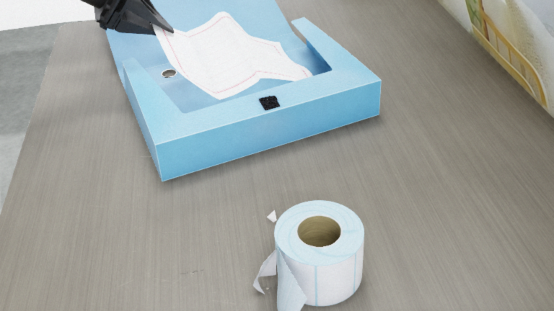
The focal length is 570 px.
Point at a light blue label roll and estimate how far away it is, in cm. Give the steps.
Location: (328, 276)
Edges: (317, 200), (322, 305)
Span in pixels = √((322 − 317)² + (305 − 200)²) = 105 px
True span ≈ 10.4 cm
Distance = focal length × true span / span in pixels = 570 × 10.4 / 105 = 56.5 cm
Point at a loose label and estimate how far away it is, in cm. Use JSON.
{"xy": [271, 267], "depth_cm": 56.6}
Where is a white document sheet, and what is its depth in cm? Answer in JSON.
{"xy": [227, 50], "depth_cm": 83.5}
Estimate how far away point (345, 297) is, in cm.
55.5
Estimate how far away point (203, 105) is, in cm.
84.7
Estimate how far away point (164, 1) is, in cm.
104.1
